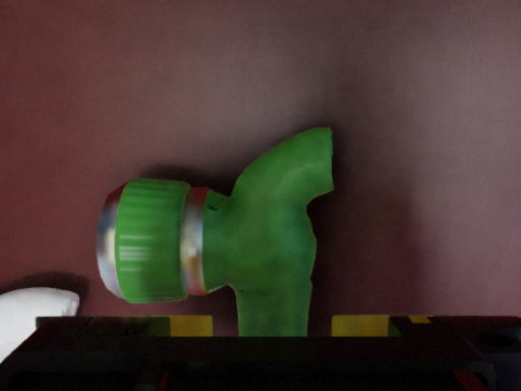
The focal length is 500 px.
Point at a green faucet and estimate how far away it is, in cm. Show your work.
Position in the image: (141, 218)
Edge pixels: (96, 231), (313, 231)
Size in pixels = 313 - 96 = 217 px
Actual size ≈ 6.8 cm
Distance = focal length * actual size / size in pixels = 500 * 6.8 / 217 = 15.7 cm
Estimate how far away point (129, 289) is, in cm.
15.5
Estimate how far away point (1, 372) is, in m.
0.072
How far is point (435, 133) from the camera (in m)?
0.169
